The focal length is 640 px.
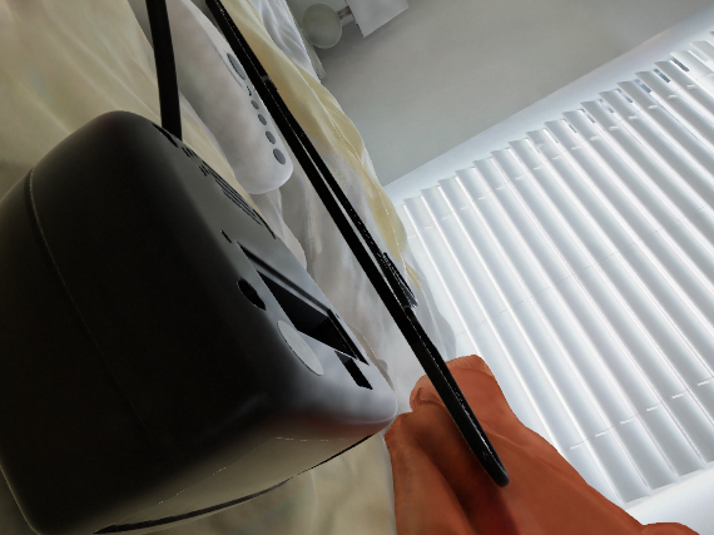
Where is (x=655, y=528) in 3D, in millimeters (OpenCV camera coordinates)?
(166, 145, 326)

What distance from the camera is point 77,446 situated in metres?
0.08

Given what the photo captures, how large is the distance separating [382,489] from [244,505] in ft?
0.26

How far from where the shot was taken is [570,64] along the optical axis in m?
1.66

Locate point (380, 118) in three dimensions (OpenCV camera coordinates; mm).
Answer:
(77, -421, 1876)

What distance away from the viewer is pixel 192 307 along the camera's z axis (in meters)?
0.08

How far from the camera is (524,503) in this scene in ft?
0.86

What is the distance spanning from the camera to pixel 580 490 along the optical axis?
311mm

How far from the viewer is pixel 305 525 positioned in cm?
16.0

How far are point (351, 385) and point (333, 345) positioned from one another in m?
0.05

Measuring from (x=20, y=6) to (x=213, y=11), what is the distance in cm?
23.9

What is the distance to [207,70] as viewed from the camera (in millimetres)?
340

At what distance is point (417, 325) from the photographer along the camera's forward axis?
1.148 feet

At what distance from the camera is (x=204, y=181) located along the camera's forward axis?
0.376ft

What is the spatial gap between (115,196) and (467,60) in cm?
189.5

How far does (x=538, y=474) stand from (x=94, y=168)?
0.27 metres

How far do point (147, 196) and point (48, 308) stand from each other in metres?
0.02

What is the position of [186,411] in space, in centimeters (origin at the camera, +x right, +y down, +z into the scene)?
(-1.9, 1.7, 7.5)
